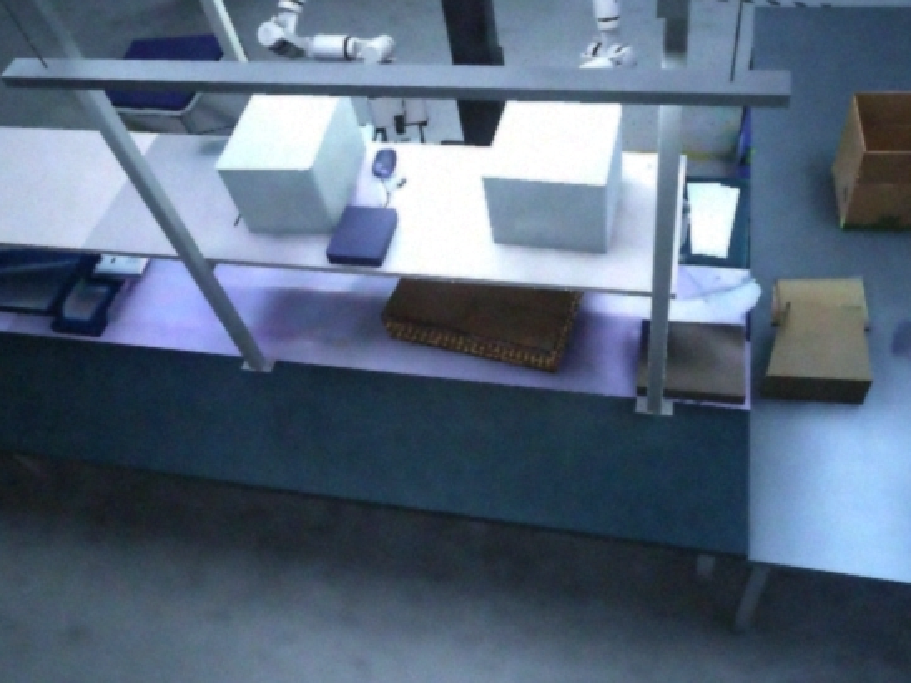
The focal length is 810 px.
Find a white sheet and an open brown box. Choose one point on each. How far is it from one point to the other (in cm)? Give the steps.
White sheet: at (710, 211), depth ≈ 229.9 cm
Open brown box: at (888, 173), depth ≈ 205.5 cm
Offset in the image plane ≈ 39.4 cm
Depth offset = 229.9 − 205.5 = 24.4 cm
Straight-line distance = √(offset in the image plane² + depth offset²) = √(39.4² + 24.4²) = 46.3 cm
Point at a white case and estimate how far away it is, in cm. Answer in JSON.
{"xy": [311, 140], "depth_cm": 175.1}
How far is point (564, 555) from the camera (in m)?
2.352
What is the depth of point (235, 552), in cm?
248.5
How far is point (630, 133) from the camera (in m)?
3.480
